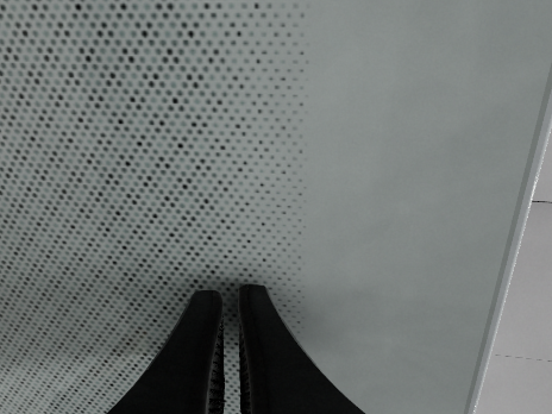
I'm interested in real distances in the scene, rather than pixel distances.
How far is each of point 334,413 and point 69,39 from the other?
0.080 m

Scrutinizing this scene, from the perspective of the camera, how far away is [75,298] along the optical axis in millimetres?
132

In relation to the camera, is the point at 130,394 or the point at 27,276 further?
the point at 27,276

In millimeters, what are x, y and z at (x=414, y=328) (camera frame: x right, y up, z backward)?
(31, -28, -120)

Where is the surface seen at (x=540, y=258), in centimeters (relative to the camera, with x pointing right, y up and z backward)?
(50.0, -9.6, -100.8)

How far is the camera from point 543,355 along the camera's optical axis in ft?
2.746

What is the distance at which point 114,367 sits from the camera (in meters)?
0.144

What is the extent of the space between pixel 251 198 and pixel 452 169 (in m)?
0.040

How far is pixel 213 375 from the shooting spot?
96mm

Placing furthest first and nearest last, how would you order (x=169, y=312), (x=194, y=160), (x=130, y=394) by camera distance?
(x=169, y=312)
(x=194, y=160)
(x=130, y=394)

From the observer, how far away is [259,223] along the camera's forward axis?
111 millimetres

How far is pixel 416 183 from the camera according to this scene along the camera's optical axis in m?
0.101

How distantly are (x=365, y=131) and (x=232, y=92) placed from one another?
26mm

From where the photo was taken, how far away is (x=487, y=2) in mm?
82

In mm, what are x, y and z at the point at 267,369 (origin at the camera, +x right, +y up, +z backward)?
(-2, -26, -85)

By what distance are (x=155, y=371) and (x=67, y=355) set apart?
0.239 ft

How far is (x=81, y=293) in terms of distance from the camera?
0.131 metres

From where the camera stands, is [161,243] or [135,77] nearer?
[135,77]

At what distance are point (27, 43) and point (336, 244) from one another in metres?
0.075

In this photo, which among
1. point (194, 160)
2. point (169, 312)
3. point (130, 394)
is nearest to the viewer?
point (130, 394)

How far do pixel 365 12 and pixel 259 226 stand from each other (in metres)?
0.049

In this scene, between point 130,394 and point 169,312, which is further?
point 169,312

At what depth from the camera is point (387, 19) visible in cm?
8.6
